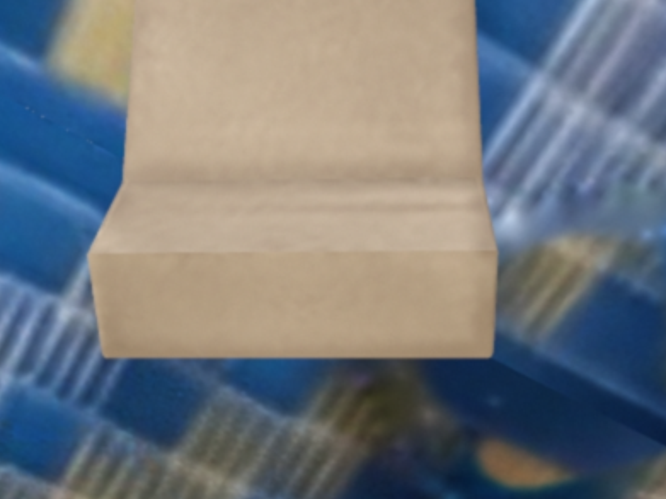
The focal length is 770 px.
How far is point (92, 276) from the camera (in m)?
0.092
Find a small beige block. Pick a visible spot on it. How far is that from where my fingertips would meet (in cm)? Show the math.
Where the fingertips would meet: pixel (303, 258), depth: about 8.6 cm
Small beige block: pixel (261, 232), depth: about 9.2 cm
Forward = object depth - fingertip depth = 9.2 - 8.6 = 0.6 cm
Right of the fingertips: about -0.5 cm
Down from the fingertips: about -0.3 cm
Total distance = sqrt(forward^2 + right^2 + down^2) = sqrt(0.6^2 + (-0.5)^2 + (-0.3)^2) = 0.8 cm
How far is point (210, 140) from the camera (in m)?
0.104
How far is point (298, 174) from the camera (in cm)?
10.2
